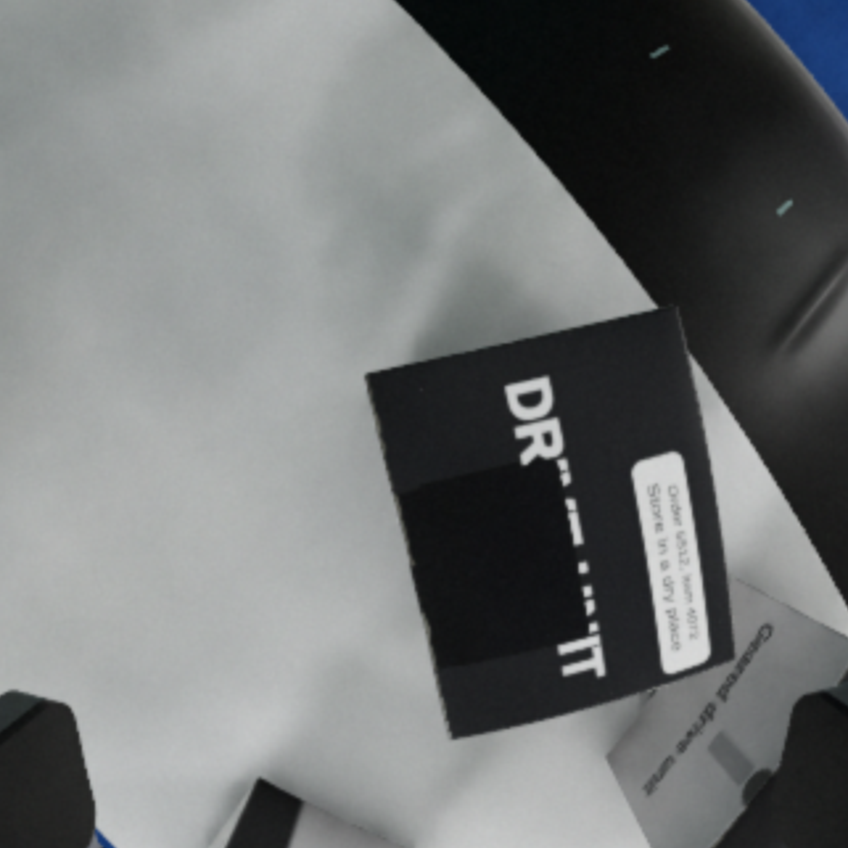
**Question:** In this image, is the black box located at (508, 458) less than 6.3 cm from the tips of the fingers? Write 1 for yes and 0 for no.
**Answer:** 1

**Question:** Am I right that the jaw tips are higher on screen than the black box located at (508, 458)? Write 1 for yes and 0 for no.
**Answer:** 0

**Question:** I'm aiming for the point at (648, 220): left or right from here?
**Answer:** Right

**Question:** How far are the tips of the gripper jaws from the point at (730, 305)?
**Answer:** 23.8 cm

